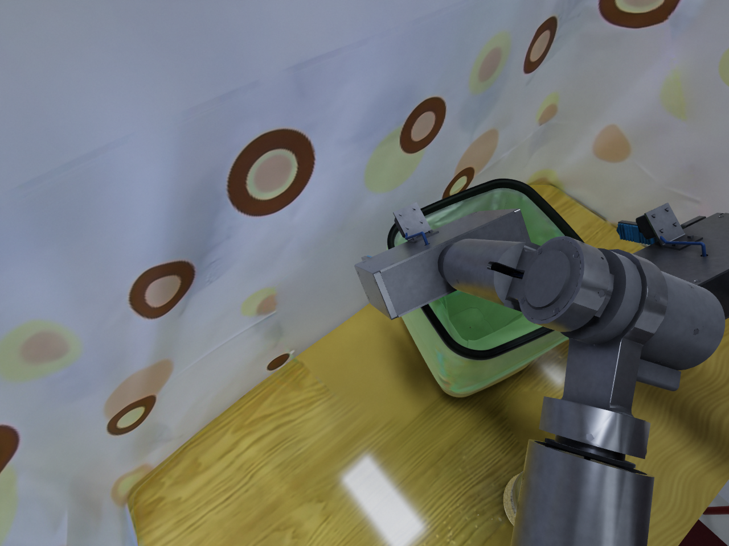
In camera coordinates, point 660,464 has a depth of 648 millimetres.
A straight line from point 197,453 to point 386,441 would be 314 millimetres long.
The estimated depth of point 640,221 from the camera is 423 millimetres.
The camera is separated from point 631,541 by 196 millimetres.
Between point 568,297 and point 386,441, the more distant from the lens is point 386,441.
